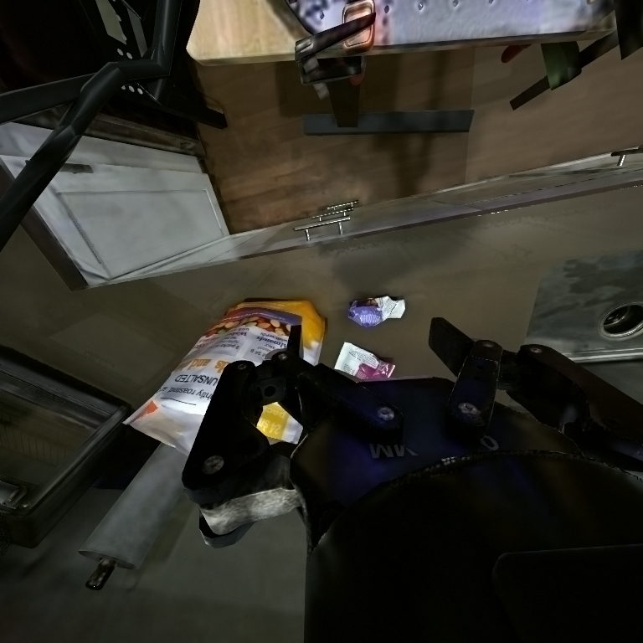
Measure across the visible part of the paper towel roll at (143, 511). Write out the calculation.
Actual span: about 12.5 cm
Edge pixels: (120, 494), (162, 526)
Span in the image = sqrt((162 - 120)^2 + (526 - 494)^2) = 53 px
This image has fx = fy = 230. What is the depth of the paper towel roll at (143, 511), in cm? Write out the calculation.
Depth = focal length * actual span / span in the image = 230 * 12.5 / 53 = 54.2 cm
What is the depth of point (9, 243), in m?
0.489
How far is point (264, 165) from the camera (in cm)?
114.8
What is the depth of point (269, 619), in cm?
46.7
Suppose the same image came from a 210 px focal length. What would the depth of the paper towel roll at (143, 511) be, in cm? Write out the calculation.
Depth = focal length * actual span / span in the image = 210 * 12.5 / 53 = 49.5 cm
